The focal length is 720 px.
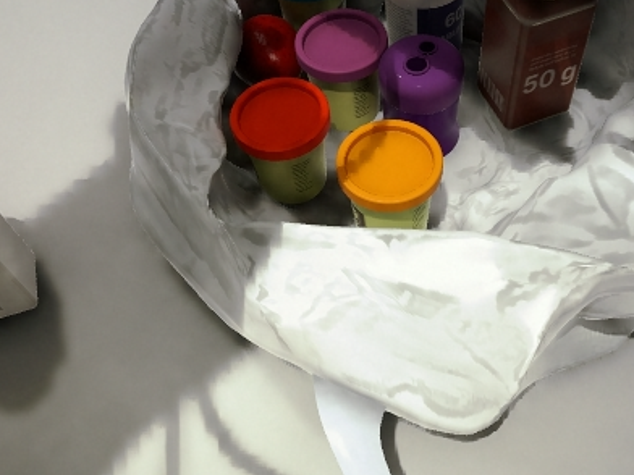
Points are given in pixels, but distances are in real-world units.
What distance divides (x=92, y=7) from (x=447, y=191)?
294mm

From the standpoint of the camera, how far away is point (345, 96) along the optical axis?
0.390 m

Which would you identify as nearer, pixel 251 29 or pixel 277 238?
pixel 277 238

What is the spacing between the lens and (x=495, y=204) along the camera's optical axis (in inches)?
14.74

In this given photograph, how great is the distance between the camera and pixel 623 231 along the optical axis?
1.007ft

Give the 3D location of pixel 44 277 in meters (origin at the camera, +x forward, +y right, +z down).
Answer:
(0.391, -0.146, 0.021)

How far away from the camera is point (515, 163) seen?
390mm

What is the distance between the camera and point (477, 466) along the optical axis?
31.4 cm

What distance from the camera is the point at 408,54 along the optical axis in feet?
1.195

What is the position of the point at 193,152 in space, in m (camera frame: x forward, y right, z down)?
(0.348, -0.060, -0.041)

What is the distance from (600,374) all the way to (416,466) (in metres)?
0.096

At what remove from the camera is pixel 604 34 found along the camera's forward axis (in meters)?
0.383

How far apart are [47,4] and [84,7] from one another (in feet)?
0.097

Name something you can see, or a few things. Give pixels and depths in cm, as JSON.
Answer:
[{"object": "brown bottle", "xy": [532, 47], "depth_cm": 35.3}]

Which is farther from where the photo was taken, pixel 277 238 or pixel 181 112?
pixel 181 112

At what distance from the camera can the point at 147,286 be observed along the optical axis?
38.1 centimetres

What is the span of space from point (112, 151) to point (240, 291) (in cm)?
17.7

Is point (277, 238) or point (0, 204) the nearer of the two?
point (277, 238)
